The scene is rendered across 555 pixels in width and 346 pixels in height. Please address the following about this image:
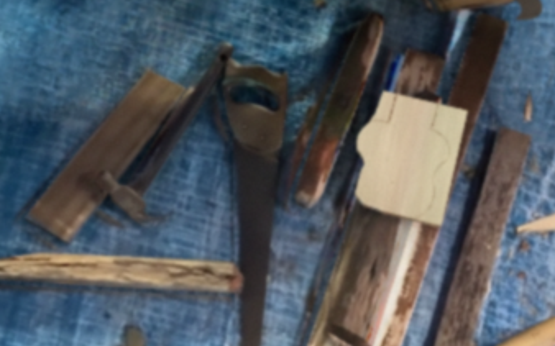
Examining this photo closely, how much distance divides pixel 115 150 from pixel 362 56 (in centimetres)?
38.9

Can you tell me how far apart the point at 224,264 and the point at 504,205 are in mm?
420

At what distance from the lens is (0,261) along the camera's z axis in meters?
2.309

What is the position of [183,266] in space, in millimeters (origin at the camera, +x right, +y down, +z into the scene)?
(-136, 134, 2309)

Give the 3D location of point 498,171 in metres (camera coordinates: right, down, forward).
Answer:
(0.325, -0.002, 2.362)

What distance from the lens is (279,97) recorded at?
93.90 inches

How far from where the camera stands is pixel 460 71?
94.66 inches

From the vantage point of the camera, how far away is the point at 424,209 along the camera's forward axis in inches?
90.36

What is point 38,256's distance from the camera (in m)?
2.311

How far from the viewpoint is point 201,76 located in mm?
2381

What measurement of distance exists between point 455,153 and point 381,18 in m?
0.244

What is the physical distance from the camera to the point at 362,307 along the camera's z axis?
2.269m

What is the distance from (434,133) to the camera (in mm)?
2334

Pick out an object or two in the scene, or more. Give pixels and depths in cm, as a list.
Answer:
- long dark plank [473, 274]: 231.8 cm
- handsaw [253, 146]: 236.4 cm
- short brown board [138, 107]: 238.0 cm
- weathered wooden plank [348, 318]: 226.5 cm
- weathered wooden stick [135, 274]: 230.4 cm

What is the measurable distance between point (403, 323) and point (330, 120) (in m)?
0.316
